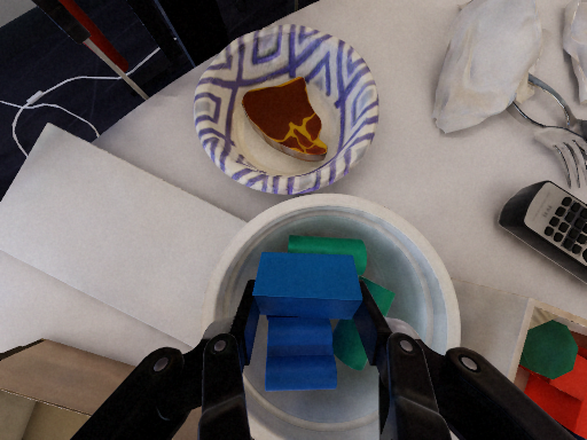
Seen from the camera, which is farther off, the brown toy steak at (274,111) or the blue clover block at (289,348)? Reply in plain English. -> Probably the brown toy steak.
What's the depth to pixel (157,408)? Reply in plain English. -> The camera is 2.4 inches from pixel (157,408).
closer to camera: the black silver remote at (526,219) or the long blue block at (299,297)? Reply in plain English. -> The long blue block, it seems.
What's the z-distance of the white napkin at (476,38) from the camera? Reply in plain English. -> 6.3 inches or so.
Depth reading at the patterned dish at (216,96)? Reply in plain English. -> About 6.0 inches from the camera.
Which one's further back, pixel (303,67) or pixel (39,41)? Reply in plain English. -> Pixel (39,41).
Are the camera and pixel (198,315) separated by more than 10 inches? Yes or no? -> No
